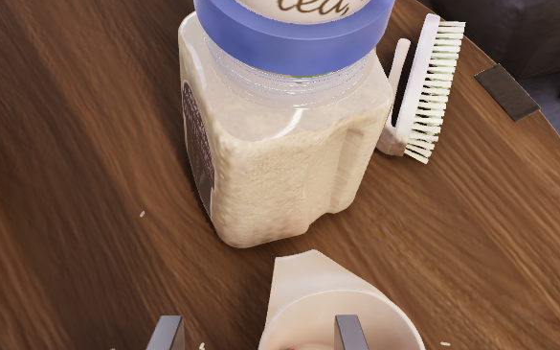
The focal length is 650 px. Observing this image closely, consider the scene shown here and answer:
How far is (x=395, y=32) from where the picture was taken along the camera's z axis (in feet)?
1.781

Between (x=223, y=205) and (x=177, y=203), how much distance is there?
0.227 ft

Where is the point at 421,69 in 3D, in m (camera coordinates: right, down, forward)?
(0.102, -0.075, 0.478)

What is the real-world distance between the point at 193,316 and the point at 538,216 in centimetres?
25.2

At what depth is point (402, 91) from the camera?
0.511 metres

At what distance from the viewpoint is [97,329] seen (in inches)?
15.36

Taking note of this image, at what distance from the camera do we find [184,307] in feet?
1.322

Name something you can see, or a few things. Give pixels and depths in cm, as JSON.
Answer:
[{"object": "scrub brush", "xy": [414, 90], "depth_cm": 46.9}, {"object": "jar", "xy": [237, 118], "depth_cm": 32.9}]

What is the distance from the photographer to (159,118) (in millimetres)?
476

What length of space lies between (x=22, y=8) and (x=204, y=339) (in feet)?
1.004

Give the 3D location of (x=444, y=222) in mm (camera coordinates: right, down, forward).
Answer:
(114, 34, 453)

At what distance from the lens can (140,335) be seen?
39.1cm

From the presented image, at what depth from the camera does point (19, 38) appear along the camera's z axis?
0.503m

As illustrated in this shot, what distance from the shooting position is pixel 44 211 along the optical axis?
1.406 feet
